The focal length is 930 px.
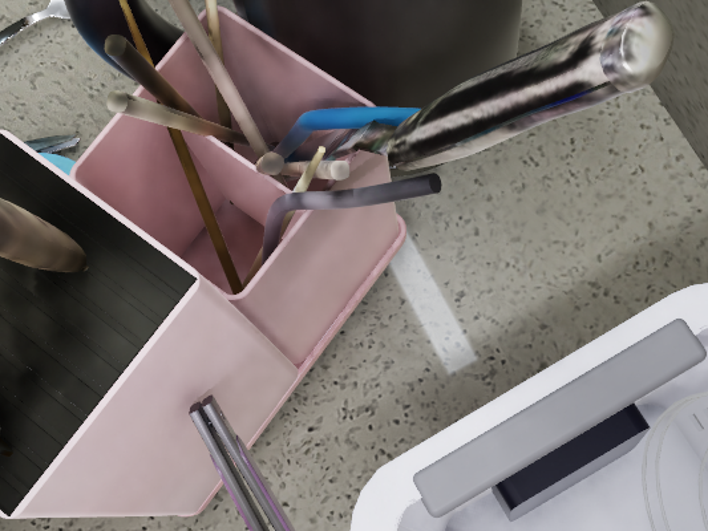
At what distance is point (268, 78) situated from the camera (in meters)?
0.434

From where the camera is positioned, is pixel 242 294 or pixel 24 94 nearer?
pixel 242 294

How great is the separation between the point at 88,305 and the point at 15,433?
0.045 metres

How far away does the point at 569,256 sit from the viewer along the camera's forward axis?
0.525 meters

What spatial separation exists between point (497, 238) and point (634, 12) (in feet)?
0.982

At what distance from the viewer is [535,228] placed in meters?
0.531

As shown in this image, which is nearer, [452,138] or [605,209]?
[452,138]

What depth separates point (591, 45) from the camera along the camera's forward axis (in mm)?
243

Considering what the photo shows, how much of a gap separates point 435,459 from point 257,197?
154 millimetres

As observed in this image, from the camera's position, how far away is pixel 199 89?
42.7 cm

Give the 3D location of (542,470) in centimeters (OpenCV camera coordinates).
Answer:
(8.6, 9.4, 42.4)

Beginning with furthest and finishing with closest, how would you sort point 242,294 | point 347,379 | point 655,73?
point 347,379 → point 242,294 → point 655,73

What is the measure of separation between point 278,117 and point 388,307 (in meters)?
0.124

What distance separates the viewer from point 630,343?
38.3cm

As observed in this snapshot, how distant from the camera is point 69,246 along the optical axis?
0.282m

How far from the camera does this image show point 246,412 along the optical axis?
0.455 m

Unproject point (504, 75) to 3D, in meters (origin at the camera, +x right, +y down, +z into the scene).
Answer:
(0.045, -0.057, 0.276)
